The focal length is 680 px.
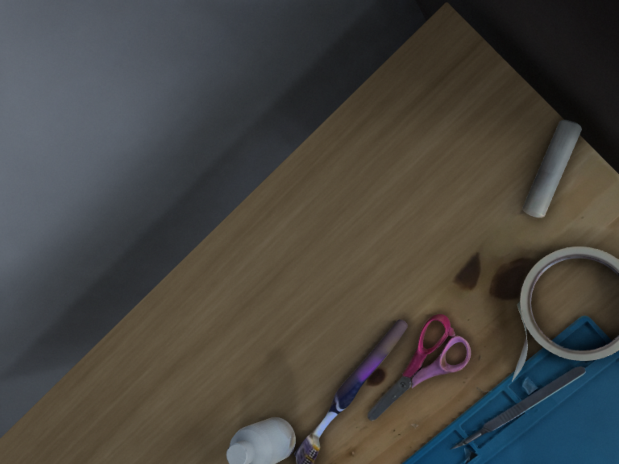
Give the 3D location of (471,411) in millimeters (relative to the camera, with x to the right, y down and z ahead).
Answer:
(152, 168, 638)

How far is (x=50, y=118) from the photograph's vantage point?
756 millimetres

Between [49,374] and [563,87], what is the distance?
1.075 metres

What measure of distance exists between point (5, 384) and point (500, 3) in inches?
41.60

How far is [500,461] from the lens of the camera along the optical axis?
24.66 inches

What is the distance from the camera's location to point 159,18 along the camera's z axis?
73.8 centimetres

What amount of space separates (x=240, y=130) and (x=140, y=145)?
18.0 cm

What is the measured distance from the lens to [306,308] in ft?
2.342

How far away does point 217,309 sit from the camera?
752 mm

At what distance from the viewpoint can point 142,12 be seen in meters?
0.715

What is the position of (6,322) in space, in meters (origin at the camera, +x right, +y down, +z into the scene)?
(-0.468, 0.140, 1.050)

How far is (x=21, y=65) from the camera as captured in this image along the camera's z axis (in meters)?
0.672

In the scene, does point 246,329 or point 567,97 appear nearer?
point 567,97

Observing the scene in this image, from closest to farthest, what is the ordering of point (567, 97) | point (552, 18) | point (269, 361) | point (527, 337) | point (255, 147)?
point (552, 18) < point (527, 337) < point (567, 97) < point (269, 361) < point (255, 147)

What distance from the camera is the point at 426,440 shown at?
65.4 centimetres

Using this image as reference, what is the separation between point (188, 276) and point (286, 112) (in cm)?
39.8

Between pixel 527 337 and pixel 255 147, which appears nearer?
pixel 527 337
